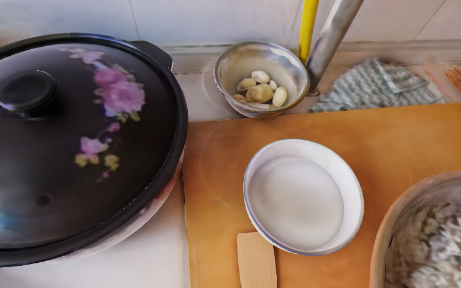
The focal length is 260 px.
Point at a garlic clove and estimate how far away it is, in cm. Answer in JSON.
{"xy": [248, 84], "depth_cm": 45.6}
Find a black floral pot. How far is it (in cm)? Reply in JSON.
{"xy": [133, 214], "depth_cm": 23.7}
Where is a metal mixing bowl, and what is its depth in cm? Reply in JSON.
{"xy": [447, 191], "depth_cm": 30.5}
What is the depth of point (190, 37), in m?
0.434
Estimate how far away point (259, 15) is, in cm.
41.5
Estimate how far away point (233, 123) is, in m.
0.405
